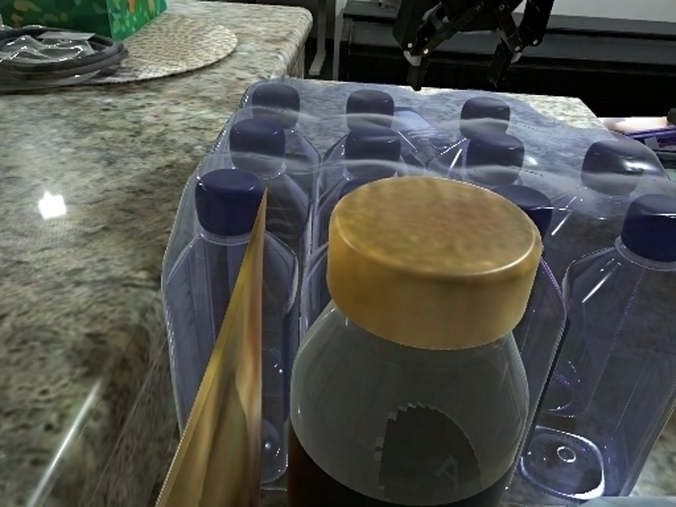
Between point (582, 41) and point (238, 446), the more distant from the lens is point (582, 41).
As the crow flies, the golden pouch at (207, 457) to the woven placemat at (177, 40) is 26.4 inches.
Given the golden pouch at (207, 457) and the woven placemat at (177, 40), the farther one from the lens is the woven placemat.
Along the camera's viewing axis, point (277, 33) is 30.3 inches out.
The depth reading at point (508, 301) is 5.0 inches.
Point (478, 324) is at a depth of 5.0 inches.
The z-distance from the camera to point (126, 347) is 10.3 inches.
